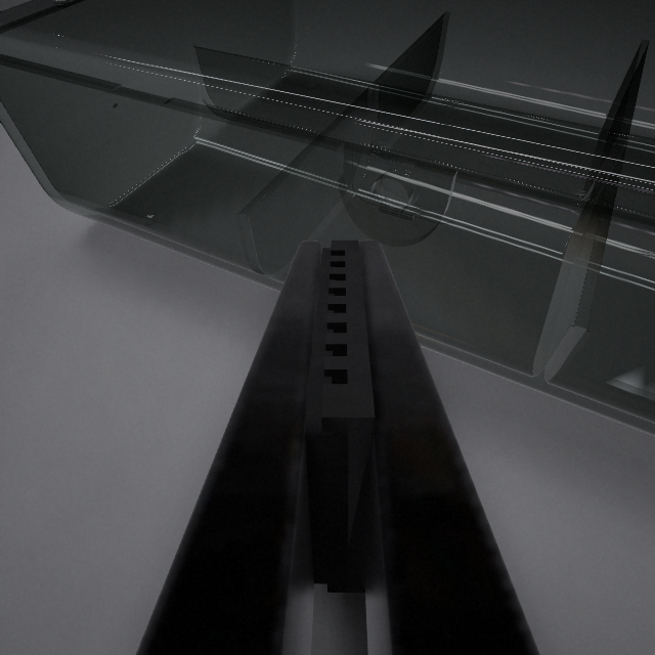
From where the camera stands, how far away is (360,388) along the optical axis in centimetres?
3.6

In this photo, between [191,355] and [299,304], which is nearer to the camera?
[299,304]

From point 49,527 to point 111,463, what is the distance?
0.042ft

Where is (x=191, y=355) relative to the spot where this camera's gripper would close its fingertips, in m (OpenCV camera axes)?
(-0.031, 0.009, 0.022)

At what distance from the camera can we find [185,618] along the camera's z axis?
0.021 metres

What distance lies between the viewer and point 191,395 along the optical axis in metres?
0.088

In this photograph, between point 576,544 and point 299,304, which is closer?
point 299,304

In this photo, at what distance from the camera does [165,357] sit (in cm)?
9.4

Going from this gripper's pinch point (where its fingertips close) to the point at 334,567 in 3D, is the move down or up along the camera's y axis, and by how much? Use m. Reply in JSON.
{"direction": "down", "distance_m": 0.026}

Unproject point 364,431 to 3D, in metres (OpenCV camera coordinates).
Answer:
(0.003, 0.008, 0.033)

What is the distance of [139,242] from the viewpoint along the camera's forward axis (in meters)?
0.117

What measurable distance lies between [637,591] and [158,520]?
0.244 ft

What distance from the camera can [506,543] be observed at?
7.0cm

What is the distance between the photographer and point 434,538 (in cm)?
2.5

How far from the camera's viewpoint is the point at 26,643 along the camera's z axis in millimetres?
63

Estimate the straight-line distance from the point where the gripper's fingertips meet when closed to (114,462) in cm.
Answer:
4.9

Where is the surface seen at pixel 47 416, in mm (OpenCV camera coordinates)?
(-54, 17, 86)

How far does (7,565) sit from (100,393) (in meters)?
0.031

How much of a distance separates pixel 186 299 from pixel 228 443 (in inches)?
3.10

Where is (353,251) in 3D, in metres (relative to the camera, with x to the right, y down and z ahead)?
(0.004, -0.011, 0.062)

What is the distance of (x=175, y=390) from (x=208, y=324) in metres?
0.017

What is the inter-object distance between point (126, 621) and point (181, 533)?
1.3 cm

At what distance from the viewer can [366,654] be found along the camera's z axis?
62 millimetres

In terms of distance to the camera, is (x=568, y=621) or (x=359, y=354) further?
(x=568, y=621)

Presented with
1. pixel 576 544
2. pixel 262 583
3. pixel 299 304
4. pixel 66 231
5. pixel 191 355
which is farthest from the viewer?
pixel 66 231

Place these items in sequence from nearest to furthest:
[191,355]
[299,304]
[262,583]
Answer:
[262,583], [299,304], [191,355]

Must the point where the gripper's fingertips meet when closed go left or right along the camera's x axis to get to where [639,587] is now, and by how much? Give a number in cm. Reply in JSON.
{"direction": "right", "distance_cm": 4.4}
